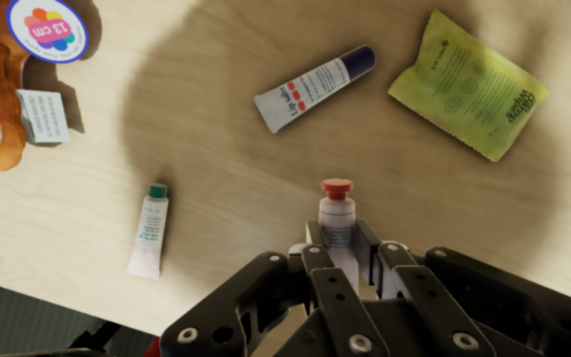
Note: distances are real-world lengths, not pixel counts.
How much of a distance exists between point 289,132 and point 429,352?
0.504 ft

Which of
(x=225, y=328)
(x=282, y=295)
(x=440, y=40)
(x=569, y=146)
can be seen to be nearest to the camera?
(x=225, y=328)

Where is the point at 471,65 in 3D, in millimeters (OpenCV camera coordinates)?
(120, -73, 178)

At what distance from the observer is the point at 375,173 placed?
0.203 metres

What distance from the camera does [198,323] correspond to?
7.9cm

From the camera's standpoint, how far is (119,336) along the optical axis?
1029mm

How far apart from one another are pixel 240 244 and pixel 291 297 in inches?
3.84

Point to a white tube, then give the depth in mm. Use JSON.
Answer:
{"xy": [276, 103], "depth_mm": 187}

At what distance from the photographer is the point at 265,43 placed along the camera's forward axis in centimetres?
19.1

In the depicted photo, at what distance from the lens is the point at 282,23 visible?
0.190m

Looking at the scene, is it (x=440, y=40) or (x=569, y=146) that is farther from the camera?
(x=569, y=146)

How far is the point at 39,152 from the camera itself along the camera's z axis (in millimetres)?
197

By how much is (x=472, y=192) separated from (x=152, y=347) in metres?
0.420

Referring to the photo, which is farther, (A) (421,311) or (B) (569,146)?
(B) (569,146)

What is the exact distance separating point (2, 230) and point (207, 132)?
0.169m

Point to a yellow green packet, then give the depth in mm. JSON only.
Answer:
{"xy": [437, 88], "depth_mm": 180}

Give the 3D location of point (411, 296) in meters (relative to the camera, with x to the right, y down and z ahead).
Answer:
(0.039, 0.036, 0.085)

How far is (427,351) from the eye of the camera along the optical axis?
0.235 ft

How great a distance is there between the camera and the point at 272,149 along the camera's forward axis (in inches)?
7.87
